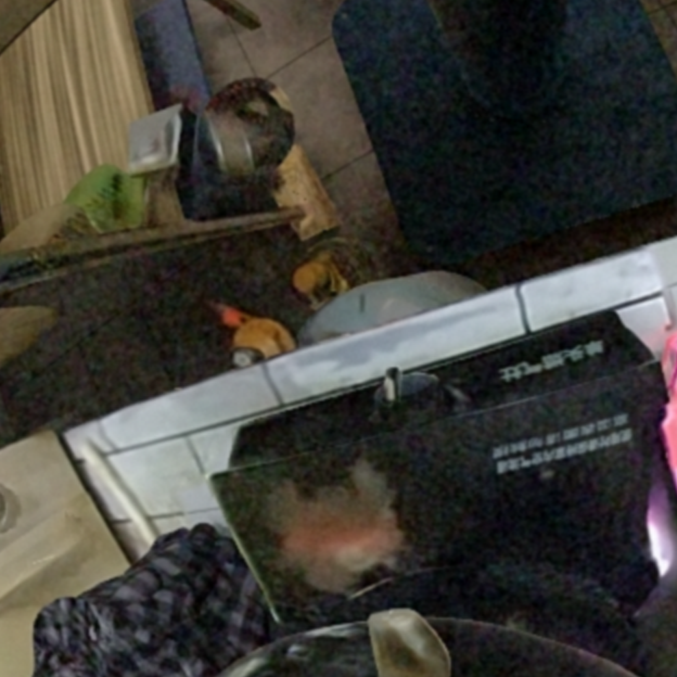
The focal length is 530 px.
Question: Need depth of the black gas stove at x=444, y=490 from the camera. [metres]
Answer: About 0.293 m

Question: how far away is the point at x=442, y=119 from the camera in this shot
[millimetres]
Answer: About 812 mm

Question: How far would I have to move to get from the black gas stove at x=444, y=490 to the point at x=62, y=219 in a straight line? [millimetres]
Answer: About 645 mm

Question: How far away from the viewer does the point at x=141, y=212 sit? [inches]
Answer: About 28.1 in

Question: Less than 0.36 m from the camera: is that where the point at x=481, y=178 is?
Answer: Nope

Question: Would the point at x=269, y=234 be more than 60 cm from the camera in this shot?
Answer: Yep

